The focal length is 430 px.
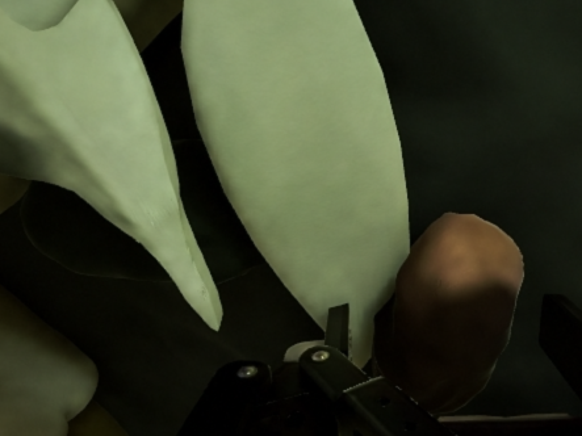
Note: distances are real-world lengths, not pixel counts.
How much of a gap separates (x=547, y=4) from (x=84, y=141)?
0.444ft

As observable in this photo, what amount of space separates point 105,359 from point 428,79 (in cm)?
24.4

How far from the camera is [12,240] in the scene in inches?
9.31

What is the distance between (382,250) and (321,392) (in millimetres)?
53

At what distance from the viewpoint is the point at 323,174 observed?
0.106 meters

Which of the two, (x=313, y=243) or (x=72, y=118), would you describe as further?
(x=313, y=243)

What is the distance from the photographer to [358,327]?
16.3 centimetres

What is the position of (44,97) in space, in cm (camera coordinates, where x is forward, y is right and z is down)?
(7.6, -3.7, -1.8)

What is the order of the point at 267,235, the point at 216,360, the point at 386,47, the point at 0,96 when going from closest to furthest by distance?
the point at 0,96 < the point at 267,235 < the point at 386,47 < the point at 216,360

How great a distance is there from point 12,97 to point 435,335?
0.116m

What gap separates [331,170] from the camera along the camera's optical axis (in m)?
0.106

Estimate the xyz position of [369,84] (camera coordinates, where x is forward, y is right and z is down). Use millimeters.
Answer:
(97, 18, -30)

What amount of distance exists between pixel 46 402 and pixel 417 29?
0.246m

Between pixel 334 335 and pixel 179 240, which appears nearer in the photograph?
pixel 179 240

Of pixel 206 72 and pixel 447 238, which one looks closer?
pixel 206 72

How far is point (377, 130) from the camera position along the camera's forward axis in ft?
0.342

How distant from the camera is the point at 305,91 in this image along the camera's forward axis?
0.303ft

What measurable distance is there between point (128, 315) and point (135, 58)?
20.7cm

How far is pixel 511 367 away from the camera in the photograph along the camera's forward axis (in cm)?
19.5

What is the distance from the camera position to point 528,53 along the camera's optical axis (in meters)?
0.132

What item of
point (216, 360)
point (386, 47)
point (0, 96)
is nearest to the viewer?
point (0, 96)

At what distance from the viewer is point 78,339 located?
266mm

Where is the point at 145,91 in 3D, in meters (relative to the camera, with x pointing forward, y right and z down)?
(0.077, -0.023, -0.020)
